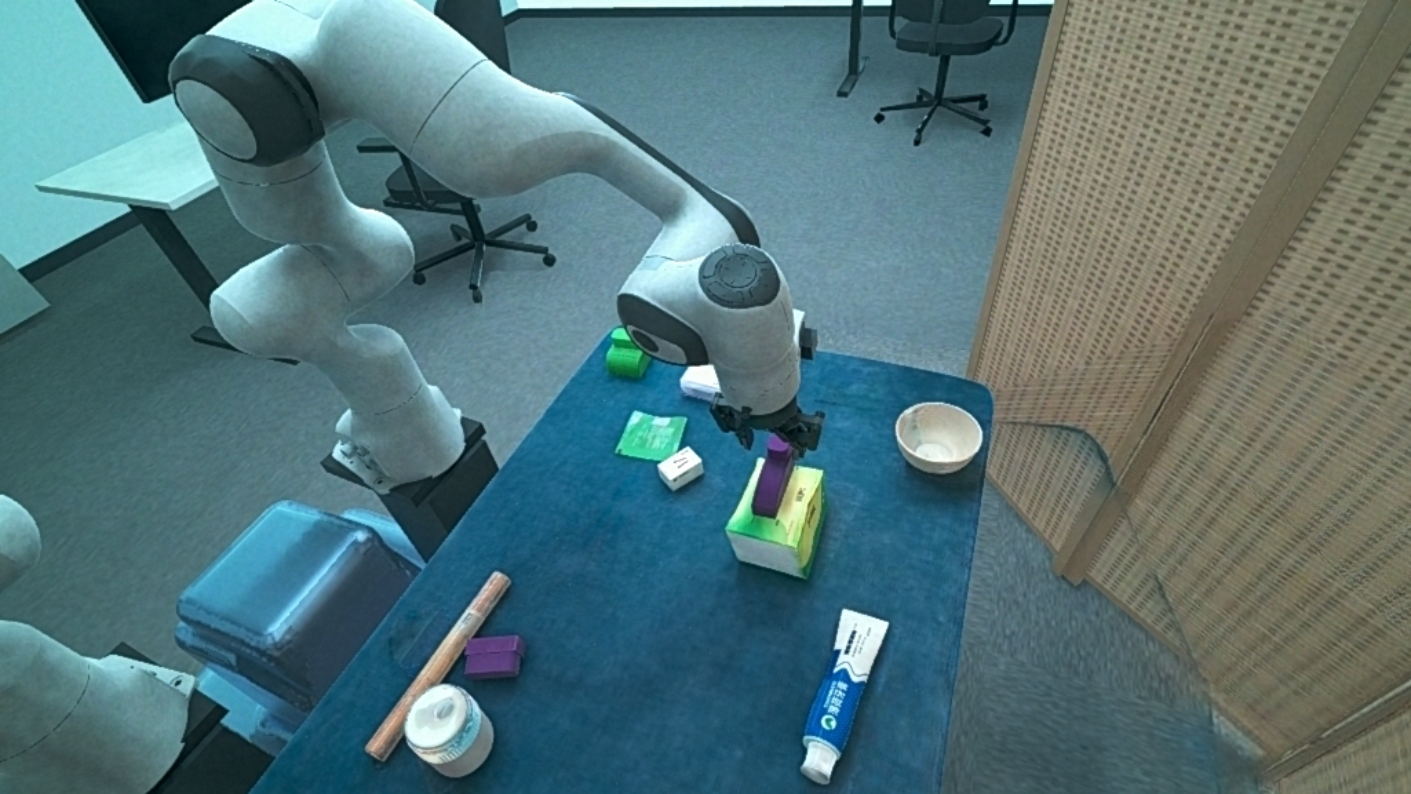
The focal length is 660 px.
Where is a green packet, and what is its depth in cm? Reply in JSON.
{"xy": [638, 432], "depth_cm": 107.9}
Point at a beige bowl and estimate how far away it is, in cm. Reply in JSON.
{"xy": [937, 426], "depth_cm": 100.3}
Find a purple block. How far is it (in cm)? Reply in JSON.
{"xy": [770, 487], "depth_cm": 84.7}
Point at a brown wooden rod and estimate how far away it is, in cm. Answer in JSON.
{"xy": [470, 619], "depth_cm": 84.0}
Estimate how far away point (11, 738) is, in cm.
62.4
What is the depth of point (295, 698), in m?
0.932
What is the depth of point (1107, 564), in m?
1.511
